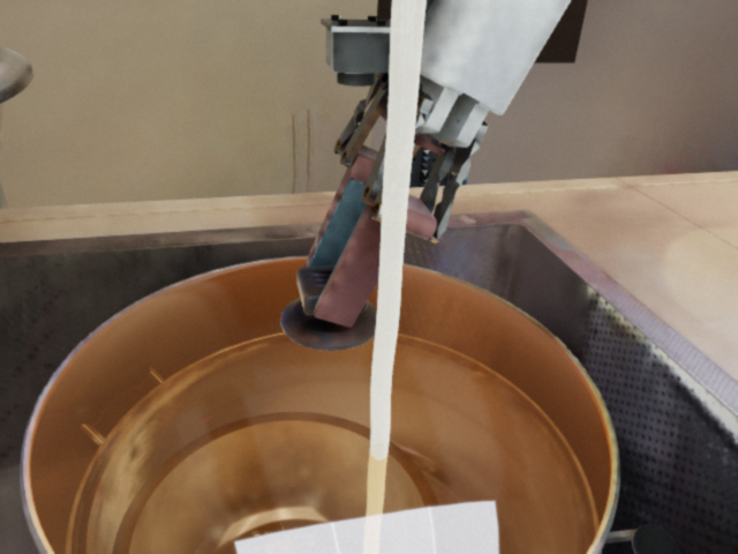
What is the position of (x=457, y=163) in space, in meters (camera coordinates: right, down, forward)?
(0.037, -0.048, 0.243)

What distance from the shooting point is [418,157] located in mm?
1129

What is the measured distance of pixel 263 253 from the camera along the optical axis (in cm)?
47.2

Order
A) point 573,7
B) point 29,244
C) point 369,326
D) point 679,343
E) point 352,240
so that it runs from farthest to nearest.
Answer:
point 573,7 > point 29,244 > point 679,343 > point 369,326 > point 352,240

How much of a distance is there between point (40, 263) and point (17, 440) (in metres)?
0.17

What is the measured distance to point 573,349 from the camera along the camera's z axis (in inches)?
17.55

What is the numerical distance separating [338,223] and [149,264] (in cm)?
21.9

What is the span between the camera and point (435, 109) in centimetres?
22.6

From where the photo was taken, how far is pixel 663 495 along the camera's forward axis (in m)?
0.36

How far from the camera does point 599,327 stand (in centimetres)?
41.6

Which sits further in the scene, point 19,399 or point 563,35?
point 563,35

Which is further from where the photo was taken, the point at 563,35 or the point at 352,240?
the point at 563,35

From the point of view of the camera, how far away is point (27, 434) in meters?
0.29

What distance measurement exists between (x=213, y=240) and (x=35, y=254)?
130 millimetres

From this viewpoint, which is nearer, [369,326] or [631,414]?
[369,326]

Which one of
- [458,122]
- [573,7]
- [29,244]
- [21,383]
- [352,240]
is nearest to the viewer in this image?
[458,122]

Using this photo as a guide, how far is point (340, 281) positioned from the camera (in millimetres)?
271

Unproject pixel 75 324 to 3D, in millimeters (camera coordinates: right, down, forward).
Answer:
(-236, 39, 461)

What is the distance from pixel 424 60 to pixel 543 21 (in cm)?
4.6

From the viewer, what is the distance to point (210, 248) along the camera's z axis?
1.506 ft

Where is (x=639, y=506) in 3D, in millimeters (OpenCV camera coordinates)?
(180, 152, 380)

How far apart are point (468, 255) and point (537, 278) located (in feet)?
0.21

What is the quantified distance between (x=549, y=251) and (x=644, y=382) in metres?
0.14
